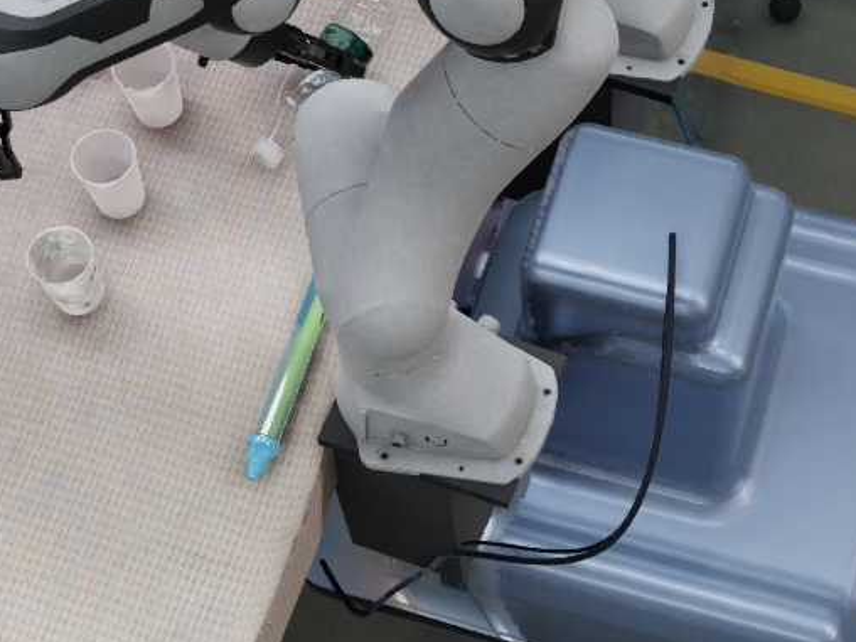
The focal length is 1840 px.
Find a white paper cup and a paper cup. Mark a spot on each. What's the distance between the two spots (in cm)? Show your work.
White paper cup: pixel (59, 265), depth ≈ 190.4 cm
Paper cup: pixel (118, 196), depth ≈ 190.5 cm
Difference across the image ≈ 9.4 cm
Depth difference = 190.5 - 190.4 = 0.1 cm
Distance = √(difference across the image² + depth difference²) = √(9.4² + 0.1²) = 9.4 cm
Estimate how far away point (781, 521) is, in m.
2.181
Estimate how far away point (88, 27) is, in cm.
133.2
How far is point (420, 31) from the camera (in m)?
2.038
